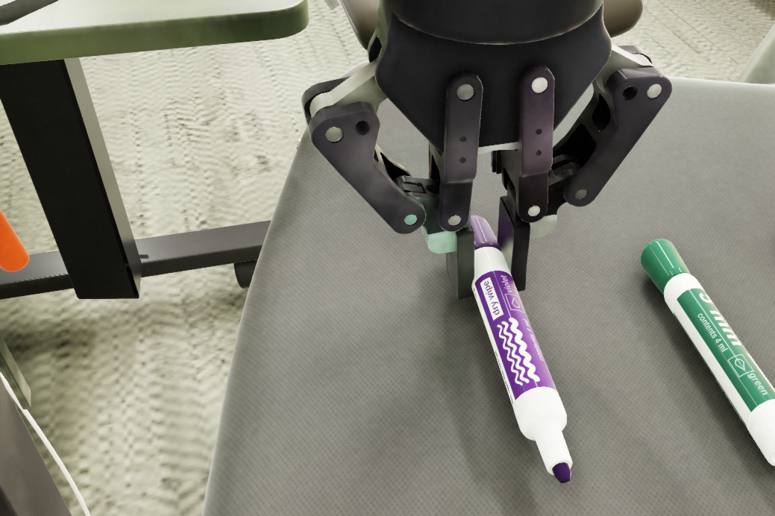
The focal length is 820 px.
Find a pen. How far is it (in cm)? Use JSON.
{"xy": [540, 426], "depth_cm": 28.5}
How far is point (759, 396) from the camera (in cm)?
29.9
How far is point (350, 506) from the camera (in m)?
0.283
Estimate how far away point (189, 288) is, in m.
1.489
